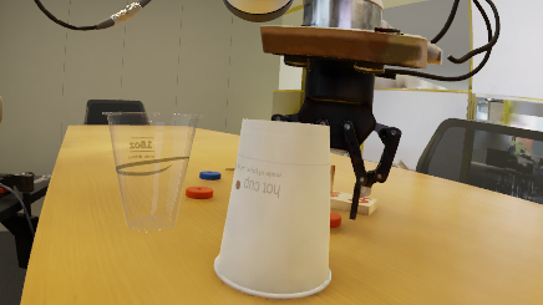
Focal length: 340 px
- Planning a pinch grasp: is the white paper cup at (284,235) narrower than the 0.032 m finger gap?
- no
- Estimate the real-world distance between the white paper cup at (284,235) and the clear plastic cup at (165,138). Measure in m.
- approximately 0.134 m
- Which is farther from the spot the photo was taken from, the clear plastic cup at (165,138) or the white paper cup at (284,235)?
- the clear plastic cup
